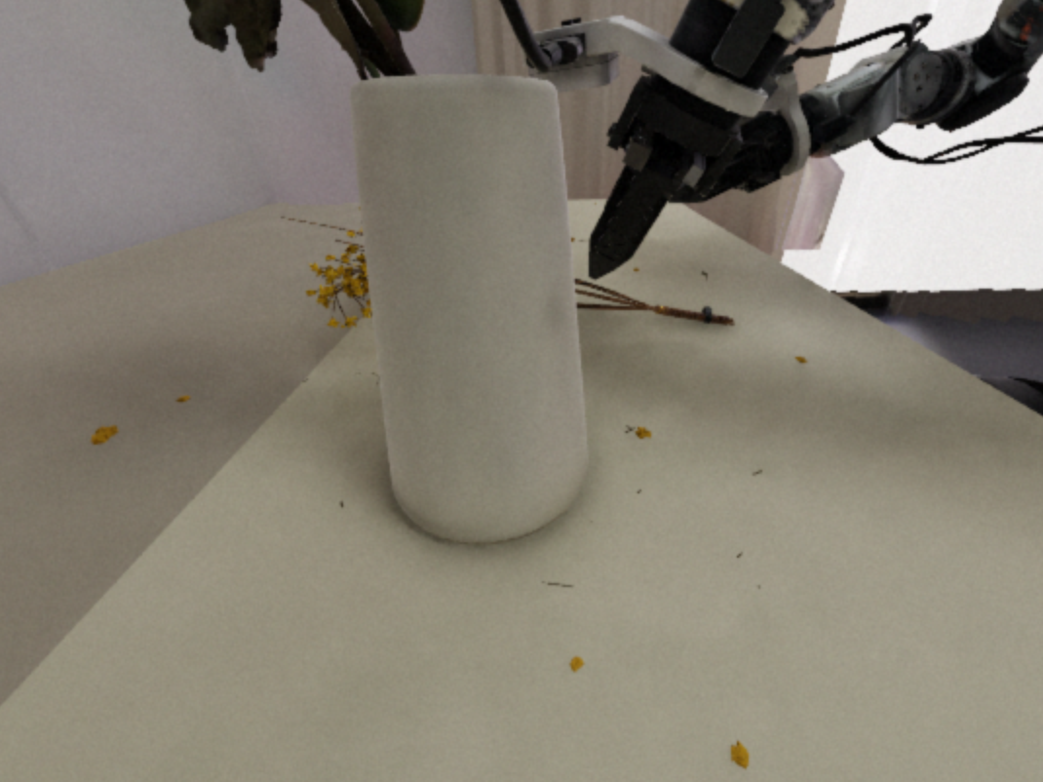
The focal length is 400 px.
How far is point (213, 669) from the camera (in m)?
0.11
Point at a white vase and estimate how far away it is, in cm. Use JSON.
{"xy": [503, 476], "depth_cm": 12.9}
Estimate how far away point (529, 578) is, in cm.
13.2
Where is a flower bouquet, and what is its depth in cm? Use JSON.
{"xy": [357, 287], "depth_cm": 22.4}
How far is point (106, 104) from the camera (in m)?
0.49
